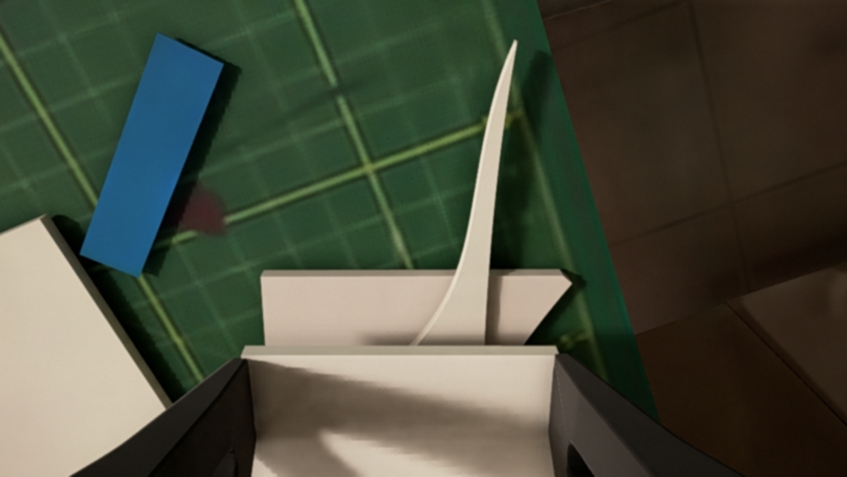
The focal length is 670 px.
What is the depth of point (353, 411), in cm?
11.3
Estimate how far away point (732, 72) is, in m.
0.857
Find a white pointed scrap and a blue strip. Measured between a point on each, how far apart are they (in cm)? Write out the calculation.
White pointed scrap: at (443, 327), depth ~ 12.9 cm
Blue strip: at (182, 103), depth ~ 11.6 cm
Offset across the image ~ 6.1 cm
Depth offset = 12.9 - 11.6 = 1.3 cm
Distance = sqrt(offset across the image**2 + depth offset**2) = sqrt(6.1**2 + 1.3**2) = 6.2 cm
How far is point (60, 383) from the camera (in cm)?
13.4
